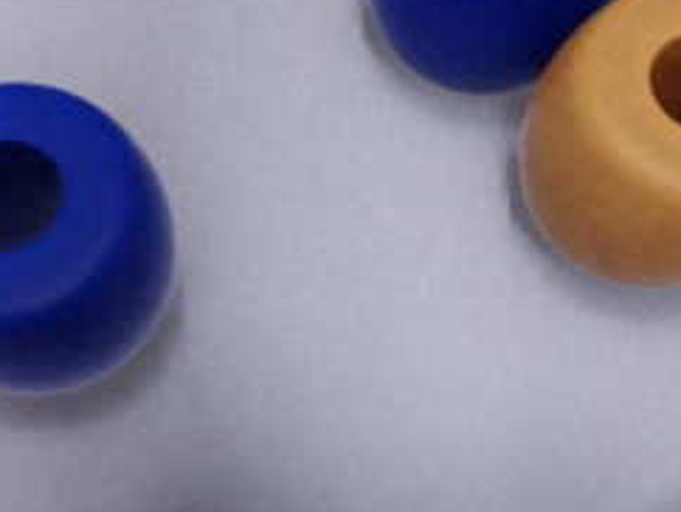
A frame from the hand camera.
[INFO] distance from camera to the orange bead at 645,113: 4 in
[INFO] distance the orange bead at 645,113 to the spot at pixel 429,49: 1 in
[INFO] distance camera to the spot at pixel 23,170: 4 in
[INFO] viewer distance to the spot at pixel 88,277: 3 in
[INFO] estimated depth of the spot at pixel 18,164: 4 in
